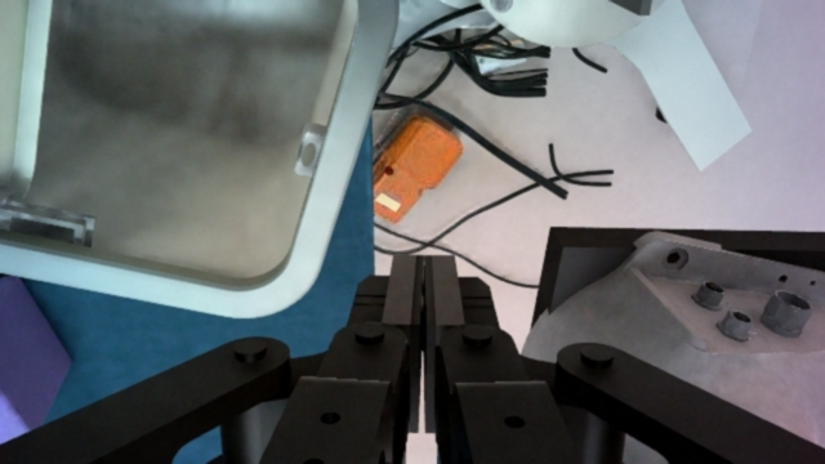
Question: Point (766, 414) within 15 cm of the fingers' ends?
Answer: no

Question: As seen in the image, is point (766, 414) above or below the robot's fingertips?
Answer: below

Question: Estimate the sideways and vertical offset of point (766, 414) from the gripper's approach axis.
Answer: 16.8 cm right / 13.3 cm down

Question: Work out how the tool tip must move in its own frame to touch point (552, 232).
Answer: 7.9 cm right / 7.9 cm down / 27.6 cm forward

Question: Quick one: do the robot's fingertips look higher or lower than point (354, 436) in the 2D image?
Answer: higher

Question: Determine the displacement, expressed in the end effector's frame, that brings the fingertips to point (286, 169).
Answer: 6.9 cm left / 2.0 cm down / 20.0 cm forward

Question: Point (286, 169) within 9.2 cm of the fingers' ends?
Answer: no

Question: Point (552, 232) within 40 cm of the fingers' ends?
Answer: yes

